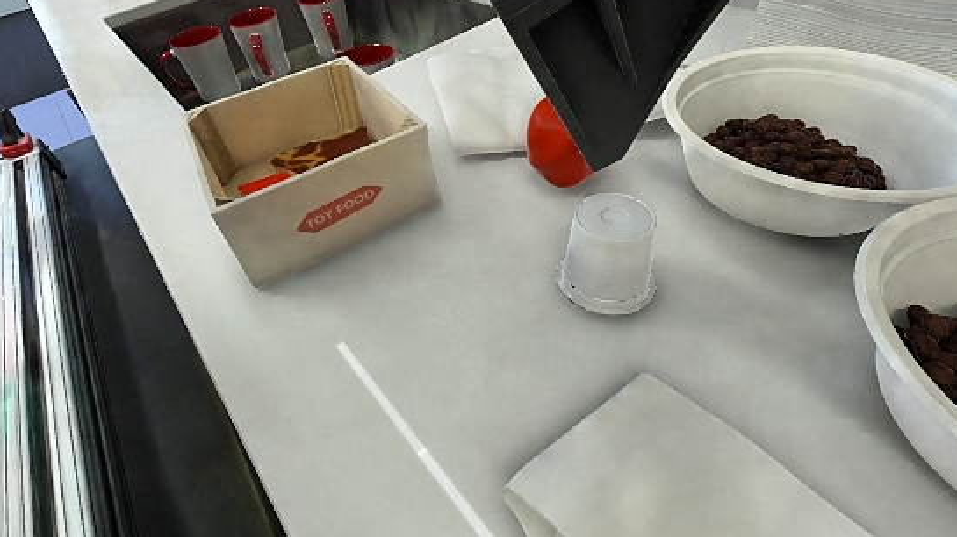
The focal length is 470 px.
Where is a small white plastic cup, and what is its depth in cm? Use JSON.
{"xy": [626, 274], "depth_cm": 22.1}
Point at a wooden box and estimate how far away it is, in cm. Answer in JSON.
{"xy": [288, 107], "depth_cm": 36.3}
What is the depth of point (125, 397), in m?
0.29
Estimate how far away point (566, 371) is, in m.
0.22
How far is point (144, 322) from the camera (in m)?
0.33
